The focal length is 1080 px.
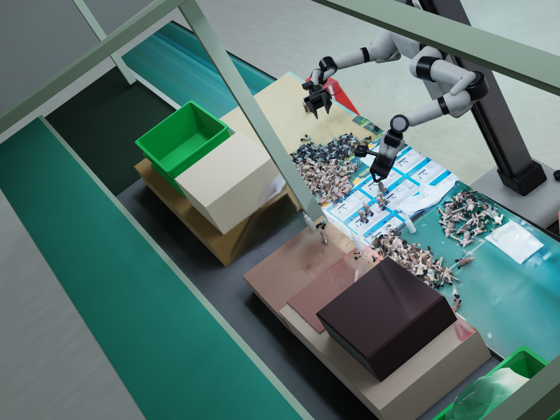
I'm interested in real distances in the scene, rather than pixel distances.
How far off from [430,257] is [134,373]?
1149mm

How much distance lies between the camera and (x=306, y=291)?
3.551 meters

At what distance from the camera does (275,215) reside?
162.68 inches

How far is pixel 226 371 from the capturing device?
3592 millimetres

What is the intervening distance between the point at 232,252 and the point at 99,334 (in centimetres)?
59.8

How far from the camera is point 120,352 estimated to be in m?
3.974

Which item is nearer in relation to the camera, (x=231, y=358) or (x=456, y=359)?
(x=456, y=359)

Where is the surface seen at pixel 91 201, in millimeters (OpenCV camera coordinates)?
(-876, -40, 5026)

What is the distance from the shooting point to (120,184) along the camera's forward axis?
5.073 m

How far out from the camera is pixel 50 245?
488.8 centimetres

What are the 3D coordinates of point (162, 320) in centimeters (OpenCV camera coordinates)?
(-43.2, 40.8, 400.0)

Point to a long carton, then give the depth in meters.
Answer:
[394, 399], 3.000 meters

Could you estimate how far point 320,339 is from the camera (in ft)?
10.960

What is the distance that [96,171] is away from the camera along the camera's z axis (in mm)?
5311

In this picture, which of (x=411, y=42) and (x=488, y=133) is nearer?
(x=411, y=42)

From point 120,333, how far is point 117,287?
0.992ft

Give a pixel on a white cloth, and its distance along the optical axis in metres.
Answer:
[428, 198], 3.751 metres

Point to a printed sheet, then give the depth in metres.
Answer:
(362, 122), 4.385 metres

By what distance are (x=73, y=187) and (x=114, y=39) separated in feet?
6.373
